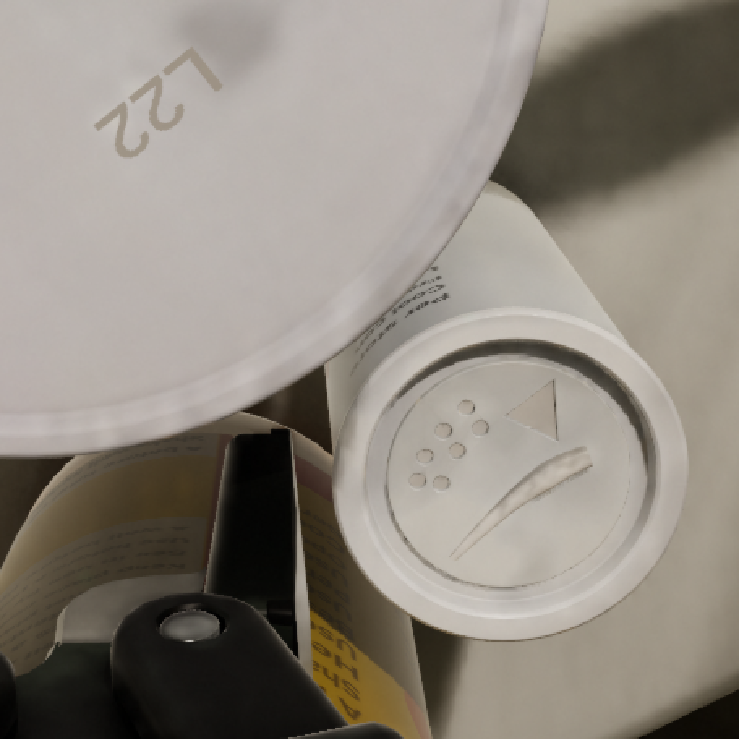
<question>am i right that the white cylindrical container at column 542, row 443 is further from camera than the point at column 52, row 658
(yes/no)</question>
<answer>yes</answer>
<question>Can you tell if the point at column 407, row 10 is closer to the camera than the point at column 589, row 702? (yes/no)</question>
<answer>yes</answer>
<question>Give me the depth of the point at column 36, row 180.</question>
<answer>12.8 centimeters</answer>
